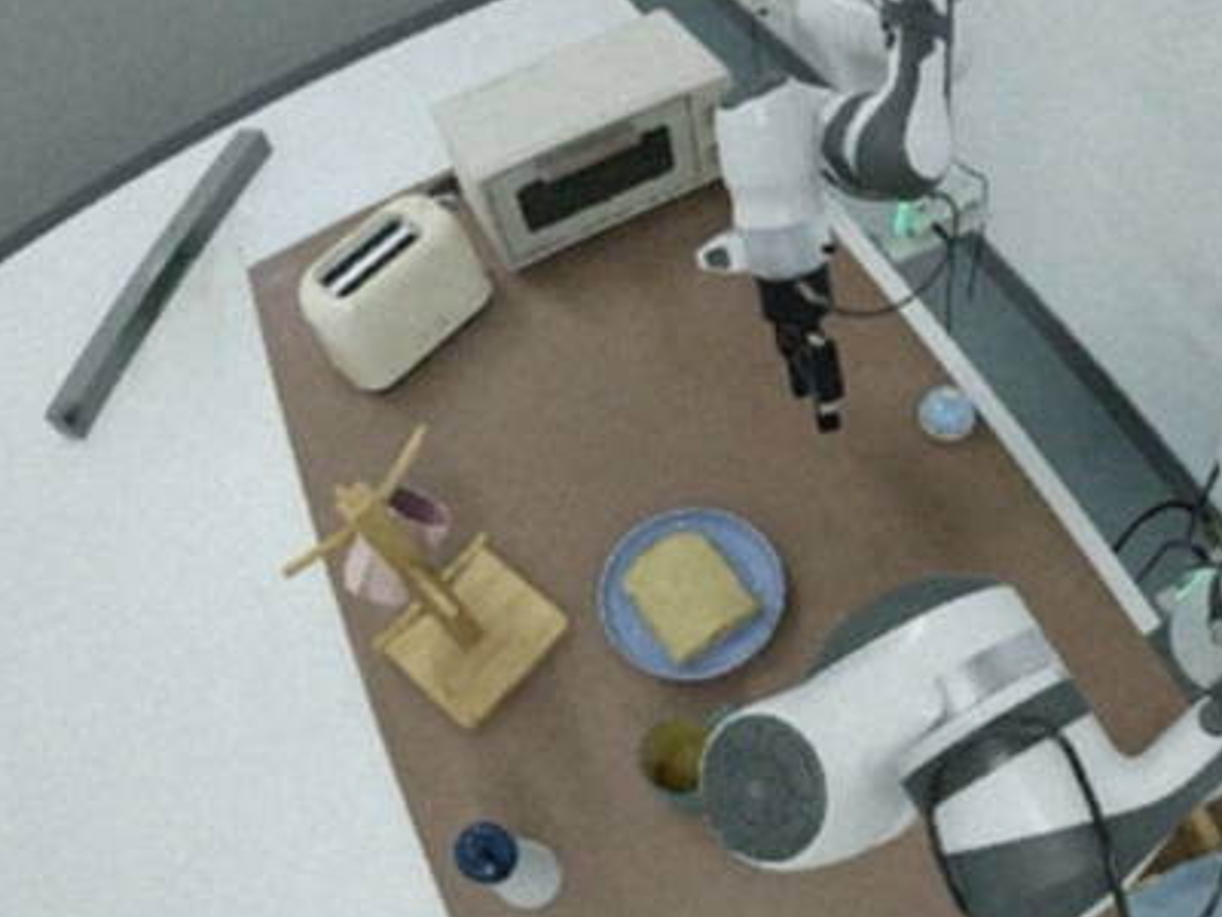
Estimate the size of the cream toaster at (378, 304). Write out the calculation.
True size ≈ 23.2 cm
Endpoints: (326, 348), (466, 232)
Size in the image = sqrt((466 - 326)^2 + (348 - 232)^2) = 182 px
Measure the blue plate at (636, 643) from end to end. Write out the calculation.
True size ≈ 19.9 cm
Endpoints: (598, 594), (781, 594)
Size in the image = 781 - 598 = 183 px
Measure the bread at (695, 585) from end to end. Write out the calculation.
True size ≈ 11.0 cm
Endpoints: (645, 623), (726, 562)
Size in the image = sqrt((726 - 645)^2 + (623 - 562)^2) = 101 px
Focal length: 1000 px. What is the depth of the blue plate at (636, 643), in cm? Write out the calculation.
Depth = focal length * true size / size in the image = 1000 * 19.9 / 183 = 108.7 cm
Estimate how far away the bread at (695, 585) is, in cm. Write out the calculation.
Depth = focal length * true size / size in the image = 1000 * 11.0 / 101 = 108.9 cm
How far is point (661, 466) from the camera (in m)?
1.172
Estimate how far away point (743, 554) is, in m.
1.101
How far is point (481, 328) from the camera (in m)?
1.302
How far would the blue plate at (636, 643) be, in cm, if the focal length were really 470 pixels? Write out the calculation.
Depth = focal length * true size / size in the image = 470 * 19.9 / 183 = 51.1 cm
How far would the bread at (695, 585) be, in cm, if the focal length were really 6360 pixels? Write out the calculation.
Depth = focal length * true size / size in the image = 6360 * 11.0 / 101 = 692.7 cm
